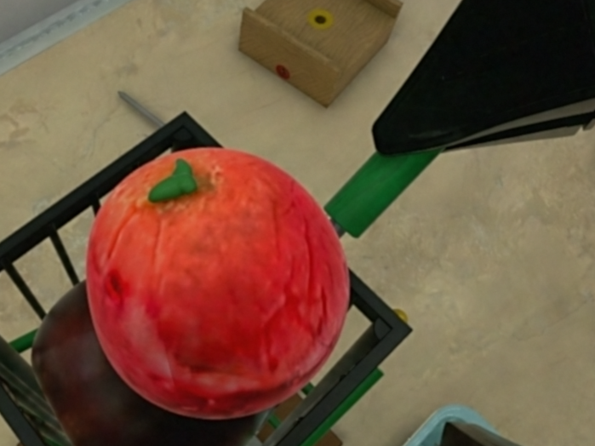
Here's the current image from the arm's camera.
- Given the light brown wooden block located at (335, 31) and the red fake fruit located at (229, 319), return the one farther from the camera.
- the light brown wooden block
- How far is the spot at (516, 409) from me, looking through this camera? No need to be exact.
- approximately 52 cm
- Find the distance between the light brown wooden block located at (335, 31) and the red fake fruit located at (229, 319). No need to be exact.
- approximately 51 cm
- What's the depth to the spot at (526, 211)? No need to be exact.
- approximately 59 cm
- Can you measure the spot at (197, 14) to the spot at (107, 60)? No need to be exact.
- approximately 11 cm
